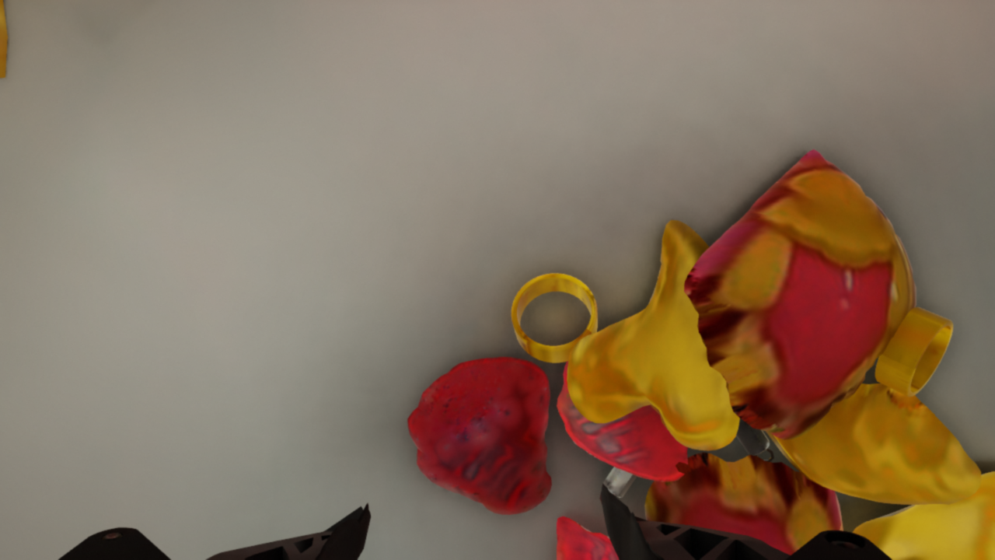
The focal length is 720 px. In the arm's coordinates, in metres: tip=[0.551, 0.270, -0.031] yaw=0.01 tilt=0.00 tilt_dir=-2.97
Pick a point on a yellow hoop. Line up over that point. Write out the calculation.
Yellow hoop: pixel (922, 336)
Where the gripper would land: (489, 450)
Offset right in the image ≈ 0.119 m
Offset up in the image ≈ 0.035 m
Image right, in the arm's axes = (cos(yaw), sin(yaw)) = (cos(0.01), sin(0.01)) = (1.000, 0.010)
Image up, in the arm's axes = (-sin(yaw), cos(yaw)) = (-0.010, 1.000)
Move = offset right × image right + offset up × image up = 0.119 × (1.000, 0.010) + 0.035 × (-0.010, 1.000) = (0.119, 0.036) m
Target = tip + move = (0.551, 0.270) + (0.119, 0.036) = (0.670, 0.306) m
Distance to move = √(0.119² + 0.036²) = 0.124 m
Already lined up (within 0.02 m)? 0.124 ≥ 0.02, so no
